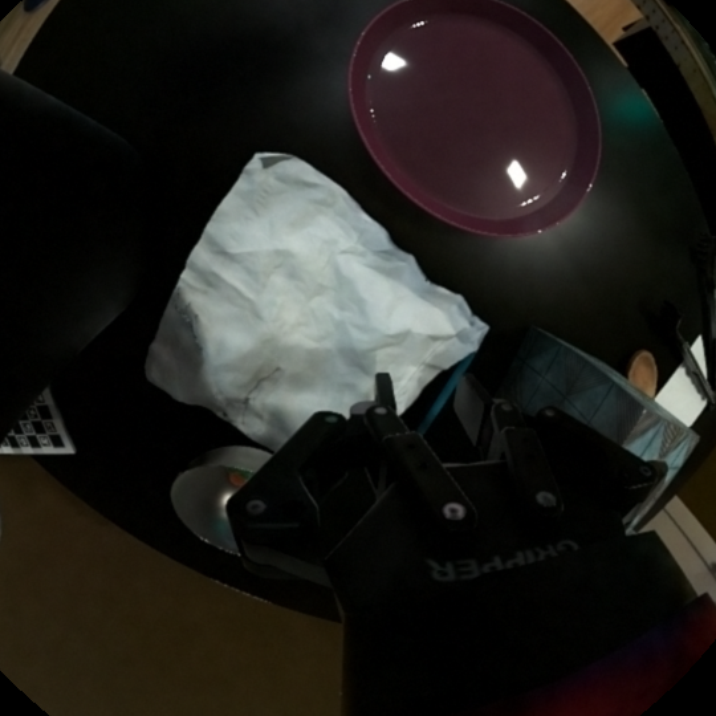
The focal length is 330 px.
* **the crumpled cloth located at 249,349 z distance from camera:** 22cm
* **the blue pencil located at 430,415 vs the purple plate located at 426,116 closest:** The purple plate
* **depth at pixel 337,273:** 21cm
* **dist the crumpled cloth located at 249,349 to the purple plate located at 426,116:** 20cm
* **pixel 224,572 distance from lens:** 37cm
